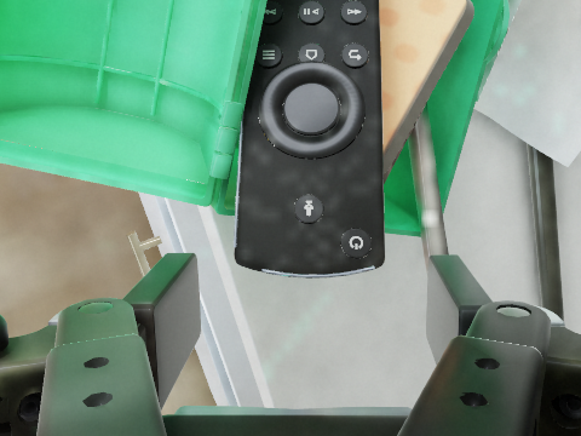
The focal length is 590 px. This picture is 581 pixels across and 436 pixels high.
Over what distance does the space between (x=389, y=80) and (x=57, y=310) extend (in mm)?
787

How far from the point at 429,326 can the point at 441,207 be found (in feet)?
0.193

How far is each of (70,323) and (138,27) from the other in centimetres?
12.7

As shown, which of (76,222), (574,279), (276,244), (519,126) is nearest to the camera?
(276,244)

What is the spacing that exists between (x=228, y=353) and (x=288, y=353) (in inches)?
9.40

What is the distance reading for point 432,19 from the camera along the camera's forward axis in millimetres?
164

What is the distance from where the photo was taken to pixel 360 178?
155mm

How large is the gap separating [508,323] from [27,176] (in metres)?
0.788

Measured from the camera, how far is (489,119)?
0.882 feet

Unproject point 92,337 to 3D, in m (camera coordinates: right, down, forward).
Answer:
(-0.029, 0.017, 0.090)

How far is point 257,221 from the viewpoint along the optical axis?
0.154 meters

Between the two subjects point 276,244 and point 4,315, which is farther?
point 4,315

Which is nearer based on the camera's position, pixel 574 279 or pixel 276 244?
pixel 276 244

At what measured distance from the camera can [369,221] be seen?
0.152 metres

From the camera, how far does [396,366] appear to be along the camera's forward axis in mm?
296

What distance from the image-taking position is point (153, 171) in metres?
0.176

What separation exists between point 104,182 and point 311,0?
0.077 meters

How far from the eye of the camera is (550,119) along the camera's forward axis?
0.257 meters

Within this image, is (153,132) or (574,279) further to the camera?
(574,279)

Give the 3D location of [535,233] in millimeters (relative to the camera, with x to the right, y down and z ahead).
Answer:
(125, 8, 297)

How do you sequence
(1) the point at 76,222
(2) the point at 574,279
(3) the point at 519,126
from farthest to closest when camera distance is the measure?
(1) the point at 76,222 > (2) the point at 574,279 > (3) the point at 519,126

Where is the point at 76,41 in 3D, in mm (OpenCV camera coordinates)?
(-68, -56, 193)

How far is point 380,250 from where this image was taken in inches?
5.92
